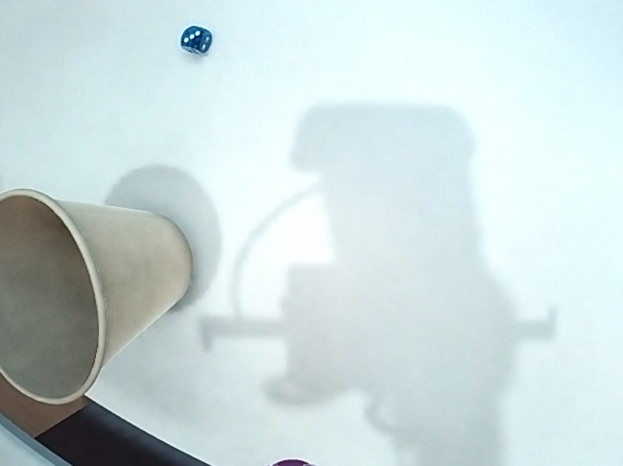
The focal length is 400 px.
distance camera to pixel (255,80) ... 8 inches
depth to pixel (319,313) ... 8 inches
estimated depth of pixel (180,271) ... 7 inches
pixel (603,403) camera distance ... 7 inches
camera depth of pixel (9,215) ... 5 inches
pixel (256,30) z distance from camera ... 7 inches
